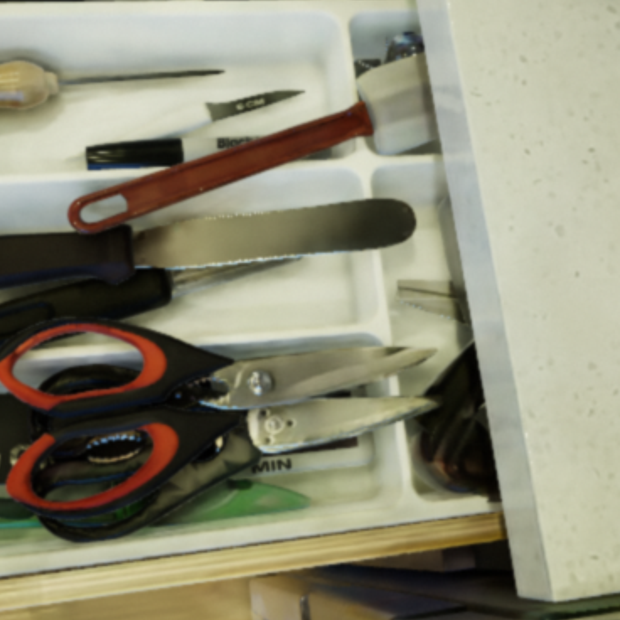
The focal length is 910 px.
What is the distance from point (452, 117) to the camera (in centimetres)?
39.8

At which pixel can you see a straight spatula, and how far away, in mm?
(120,256), 466 mm

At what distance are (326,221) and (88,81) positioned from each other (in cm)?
16.1

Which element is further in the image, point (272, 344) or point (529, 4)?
point (272, 344)

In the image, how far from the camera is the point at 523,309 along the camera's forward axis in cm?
36.2

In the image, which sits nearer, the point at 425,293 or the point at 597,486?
the point at 597,486

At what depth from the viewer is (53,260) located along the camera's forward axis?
46.6cm

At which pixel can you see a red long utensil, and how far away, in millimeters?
(403, 115), 496 millimeters

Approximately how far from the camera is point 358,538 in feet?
1.308

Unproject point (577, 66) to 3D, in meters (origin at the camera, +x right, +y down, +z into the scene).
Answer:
(0.117, -0.107, 0.395)

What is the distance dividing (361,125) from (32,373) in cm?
21.4

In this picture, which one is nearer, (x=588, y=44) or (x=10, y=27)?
(x=588, y=44)

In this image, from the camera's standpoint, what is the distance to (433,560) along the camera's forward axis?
565 millimetres

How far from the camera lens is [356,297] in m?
0.509

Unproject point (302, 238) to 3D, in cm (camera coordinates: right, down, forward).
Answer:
(-0.4, -3.8, 47.6)

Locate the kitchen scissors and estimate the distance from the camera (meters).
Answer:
(307,371), 0.451 meters

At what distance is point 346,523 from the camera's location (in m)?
0.441

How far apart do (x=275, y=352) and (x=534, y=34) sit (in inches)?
7.95

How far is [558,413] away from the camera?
35.3 cm

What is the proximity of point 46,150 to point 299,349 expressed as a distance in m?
0.183
